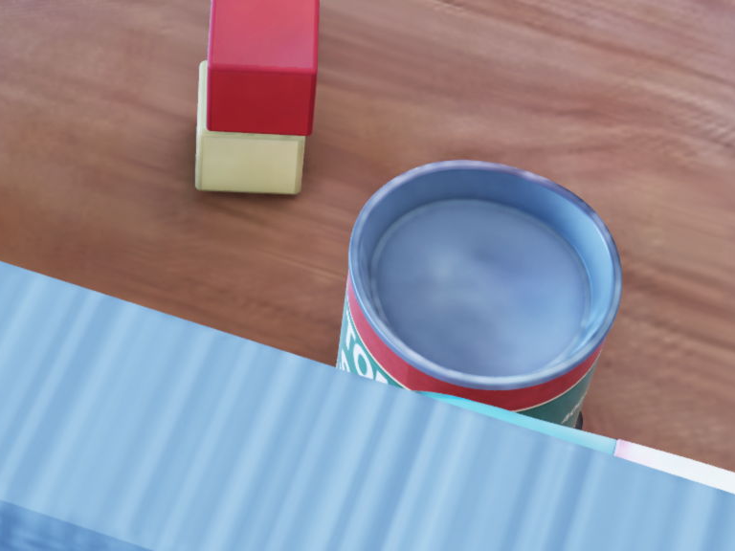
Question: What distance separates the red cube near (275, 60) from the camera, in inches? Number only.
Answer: 23.5

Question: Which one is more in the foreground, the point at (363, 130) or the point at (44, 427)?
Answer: point at (44, 427)

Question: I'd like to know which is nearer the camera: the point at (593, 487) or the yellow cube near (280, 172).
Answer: point at (593, 487)

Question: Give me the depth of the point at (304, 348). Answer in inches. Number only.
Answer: 24.1

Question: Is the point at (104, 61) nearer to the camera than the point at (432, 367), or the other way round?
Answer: point at (432, 367)

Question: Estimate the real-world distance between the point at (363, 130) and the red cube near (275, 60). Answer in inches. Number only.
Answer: 2.7

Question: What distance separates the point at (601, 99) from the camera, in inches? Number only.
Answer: 26.6

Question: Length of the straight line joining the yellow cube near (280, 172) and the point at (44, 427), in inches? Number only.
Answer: 15.9

